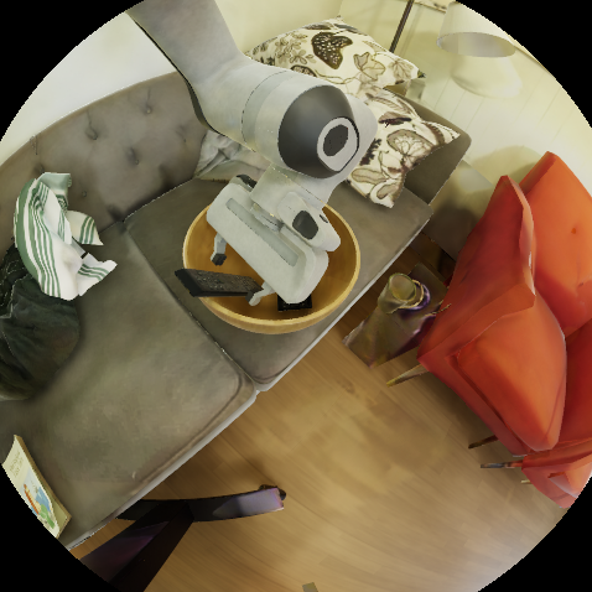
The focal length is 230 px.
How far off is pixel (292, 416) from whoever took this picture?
0.718m
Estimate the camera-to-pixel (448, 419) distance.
0.768m
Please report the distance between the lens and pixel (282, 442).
0.669m
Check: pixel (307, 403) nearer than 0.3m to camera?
no
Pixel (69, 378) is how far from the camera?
0.274m
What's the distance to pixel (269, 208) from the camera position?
0.252m
